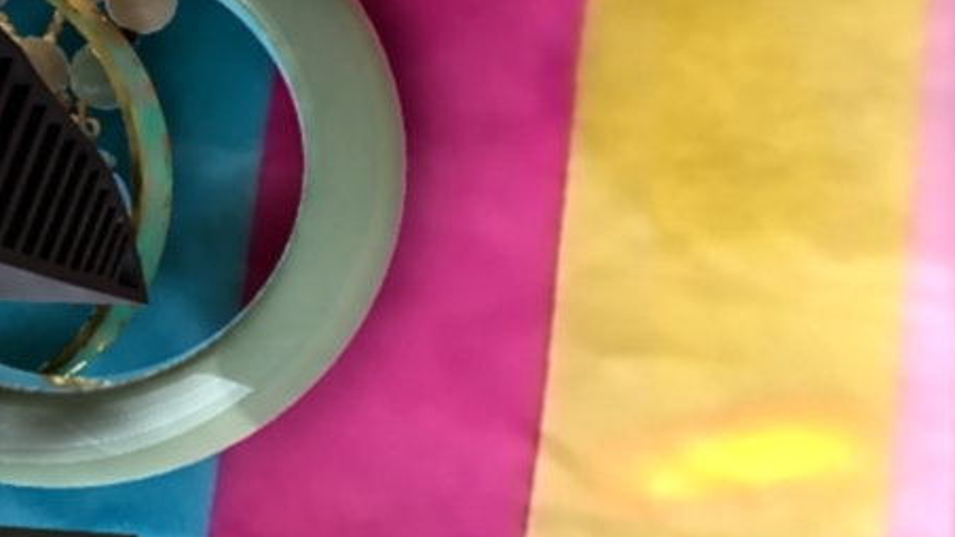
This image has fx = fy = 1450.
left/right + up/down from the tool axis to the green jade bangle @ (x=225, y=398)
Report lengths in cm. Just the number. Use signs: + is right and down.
+1.9, -0.2
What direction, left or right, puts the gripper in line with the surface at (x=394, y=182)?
right
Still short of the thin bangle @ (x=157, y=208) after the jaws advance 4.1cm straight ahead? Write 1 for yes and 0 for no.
0
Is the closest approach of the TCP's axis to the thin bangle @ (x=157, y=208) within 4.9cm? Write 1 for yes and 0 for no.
1
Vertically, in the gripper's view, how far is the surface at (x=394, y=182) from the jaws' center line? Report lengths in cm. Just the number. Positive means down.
-3.1
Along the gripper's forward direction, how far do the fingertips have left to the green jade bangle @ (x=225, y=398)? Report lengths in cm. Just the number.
1.0
